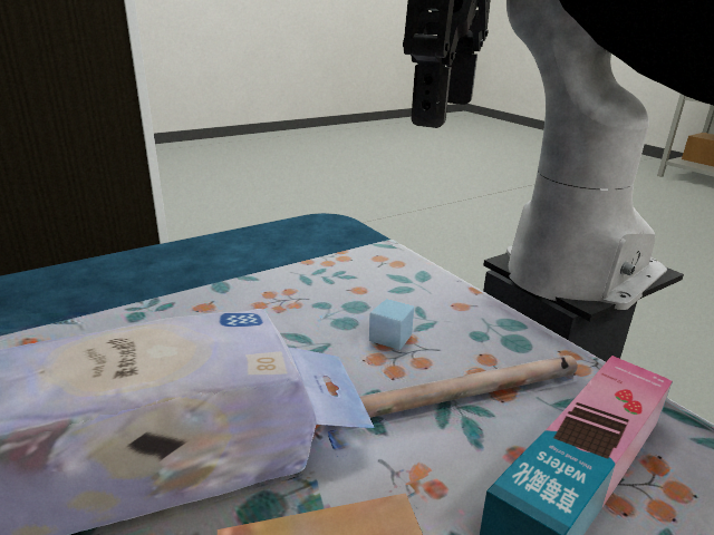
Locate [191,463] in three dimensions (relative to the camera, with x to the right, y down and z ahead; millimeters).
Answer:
(-112, 132, 367)

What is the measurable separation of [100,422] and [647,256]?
677mm

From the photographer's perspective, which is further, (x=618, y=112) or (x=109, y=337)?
(x=618, y=112)

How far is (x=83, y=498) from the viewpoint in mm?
345

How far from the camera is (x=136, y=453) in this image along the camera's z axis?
34.8cm

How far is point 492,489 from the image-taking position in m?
0.35

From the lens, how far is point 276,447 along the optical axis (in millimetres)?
394

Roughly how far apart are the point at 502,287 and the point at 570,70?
27.6 centimetres

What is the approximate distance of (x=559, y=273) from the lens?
65.3 centimetres

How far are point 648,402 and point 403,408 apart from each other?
196mm

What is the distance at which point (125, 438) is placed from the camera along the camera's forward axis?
34.2 cm

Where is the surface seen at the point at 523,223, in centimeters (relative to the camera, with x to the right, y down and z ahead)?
(21.8, -5.7, 70.6)

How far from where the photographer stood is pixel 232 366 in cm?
38.1

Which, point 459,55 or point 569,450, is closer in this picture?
point 569,450

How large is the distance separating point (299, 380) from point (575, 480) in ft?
0.64

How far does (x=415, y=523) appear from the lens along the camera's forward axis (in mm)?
126

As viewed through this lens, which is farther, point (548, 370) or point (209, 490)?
point (548, 370)

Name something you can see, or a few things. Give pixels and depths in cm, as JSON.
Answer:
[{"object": "purple tissue pack", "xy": [155, 438], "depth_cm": 35.0}, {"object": "wooden rolling pin", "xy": [387, 406], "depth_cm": 46.3}, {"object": "light blue cube block", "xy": [397, 331], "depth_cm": 55.2}]
